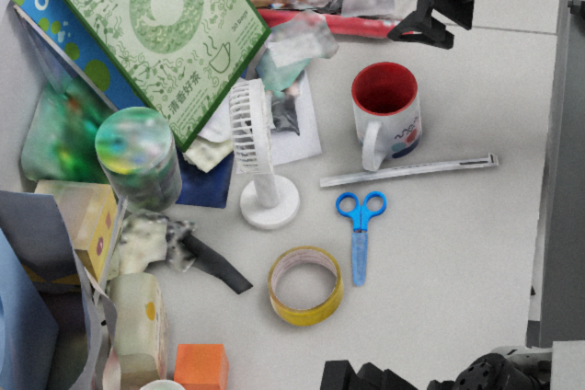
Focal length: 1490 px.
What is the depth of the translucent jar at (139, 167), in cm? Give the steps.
Actual size ~ 13.3 cm
Endpoints: (126, 108), (150, 213)
Size in pixels = sqrt((150 - 126)**2 + (213 - 108)**2) = 108 px
Distance from the camera = focal length * actual size / size in pixels = 1490 * 13.3 / 108 = 183.5 cm
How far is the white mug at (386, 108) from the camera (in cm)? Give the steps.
Actual size ~ 12.2 cm
Endpoints: (380, 62), (394, 158)
Size in pixels = sqrt((394 - 380)**2 + (158 - 62)**2) = 97 px
Distance from the camera = focal length * actual size / size in pixels = 1490 * 12.2 / 97 = 187.4 cm
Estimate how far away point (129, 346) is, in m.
1.578
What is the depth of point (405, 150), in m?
1.842
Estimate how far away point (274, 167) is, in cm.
184.6
